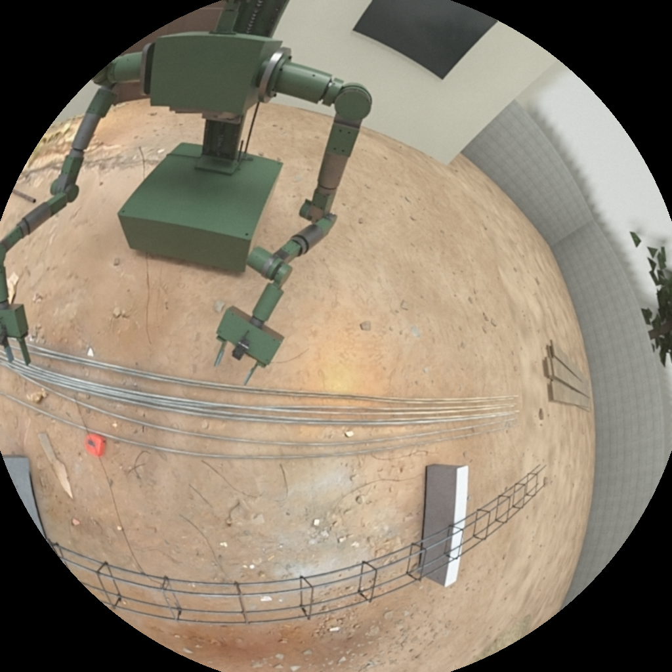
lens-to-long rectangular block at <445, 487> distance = 81.6 cm
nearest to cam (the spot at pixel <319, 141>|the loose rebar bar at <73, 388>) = The loose rebar bar at <73, 388>
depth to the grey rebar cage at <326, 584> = 41.9 cm
